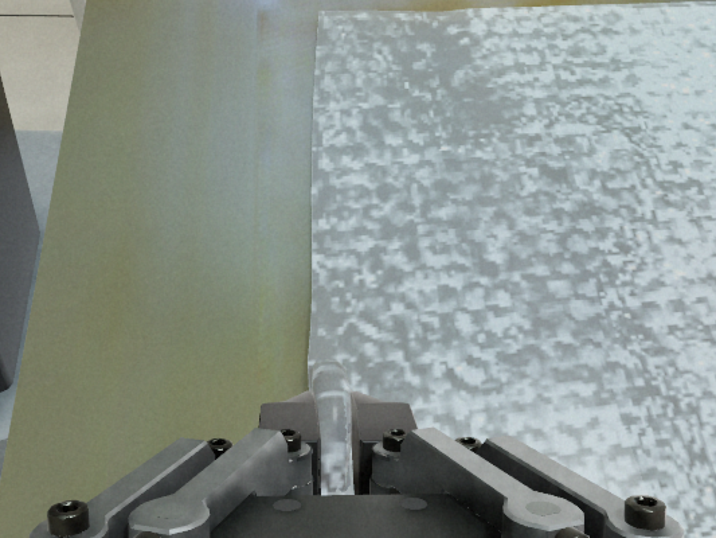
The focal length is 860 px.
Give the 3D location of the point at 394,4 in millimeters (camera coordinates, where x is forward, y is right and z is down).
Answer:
(322, 13, -99)

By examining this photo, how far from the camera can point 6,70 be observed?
1.260 m

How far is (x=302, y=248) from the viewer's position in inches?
10.47

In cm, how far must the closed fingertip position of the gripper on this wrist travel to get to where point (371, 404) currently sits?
3.8

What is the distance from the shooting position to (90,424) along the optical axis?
0.765 feet

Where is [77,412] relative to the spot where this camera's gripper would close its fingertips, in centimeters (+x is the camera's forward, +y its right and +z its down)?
(0.3, -7.0, 0.6)

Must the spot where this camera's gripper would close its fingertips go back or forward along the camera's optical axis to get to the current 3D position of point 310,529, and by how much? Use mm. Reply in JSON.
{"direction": "back", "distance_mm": 104}

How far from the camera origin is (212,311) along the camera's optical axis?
253 millimetres

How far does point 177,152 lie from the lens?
0.924 ft

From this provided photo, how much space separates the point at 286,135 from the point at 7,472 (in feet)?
0.446

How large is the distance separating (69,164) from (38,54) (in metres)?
1.113

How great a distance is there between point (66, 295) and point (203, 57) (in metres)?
0.102

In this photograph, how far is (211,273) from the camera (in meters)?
0.259

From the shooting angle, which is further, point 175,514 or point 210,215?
point 210,215

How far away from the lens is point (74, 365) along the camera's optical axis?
24.2 centimetres

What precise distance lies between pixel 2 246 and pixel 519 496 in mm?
552

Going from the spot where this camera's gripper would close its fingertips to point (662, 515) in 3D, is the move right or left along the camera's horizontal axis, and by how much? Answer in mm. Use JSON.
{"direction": "right", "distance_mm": 48}

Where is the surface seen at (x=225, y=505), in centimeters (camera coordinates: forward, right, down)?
(12.9, -2.0, 3.5)

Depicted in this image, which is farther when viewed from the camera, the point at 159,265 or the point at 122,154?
the point at 122,154

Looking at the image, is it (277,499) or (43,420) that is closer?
(277,499)

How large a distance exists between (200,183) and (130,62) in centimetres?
5.9

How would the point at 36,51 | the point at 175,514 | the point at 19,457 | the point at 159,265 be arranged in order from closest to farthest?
the point at 175,514 < the point at 19,457 < the point at 159,265 < the point at 36,51

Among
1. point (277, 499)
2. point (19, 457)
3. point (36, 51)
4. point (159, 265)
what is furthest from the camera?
point (36, 51)

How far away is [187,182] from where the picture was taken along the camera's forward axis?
0.905ft

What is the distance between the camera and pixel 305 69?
303 mm

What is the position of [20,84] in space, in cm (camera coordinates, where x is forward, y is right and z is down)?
(124.9, -49.5, -27.1)
